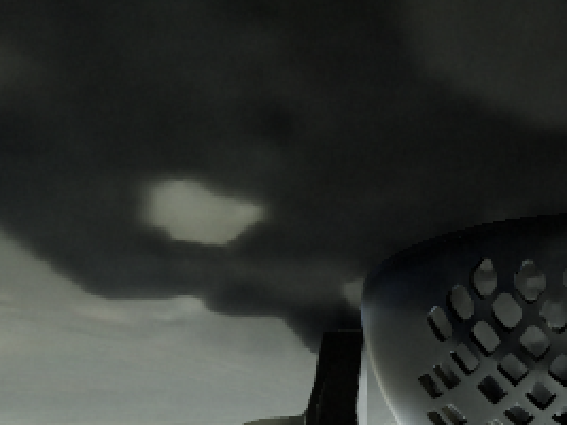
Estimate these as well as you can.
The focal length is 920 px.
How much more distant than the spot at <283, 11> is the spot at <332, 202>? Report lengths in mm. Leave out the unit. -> 32
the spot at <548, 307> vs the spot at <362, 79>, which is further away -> spot at <548, 307>
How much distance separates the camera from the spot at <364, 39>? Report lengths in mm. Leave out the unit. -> 94
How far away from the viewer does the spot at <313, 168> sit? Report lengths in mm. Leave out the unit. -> 117
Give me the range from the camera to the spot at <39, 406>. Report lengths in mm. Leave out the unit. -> 214
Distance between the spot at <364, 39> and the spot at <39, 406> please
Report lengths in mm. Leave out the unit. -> 147
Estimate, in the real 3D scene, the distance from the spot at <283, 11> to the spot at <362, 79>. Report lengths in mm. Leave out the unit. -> 13
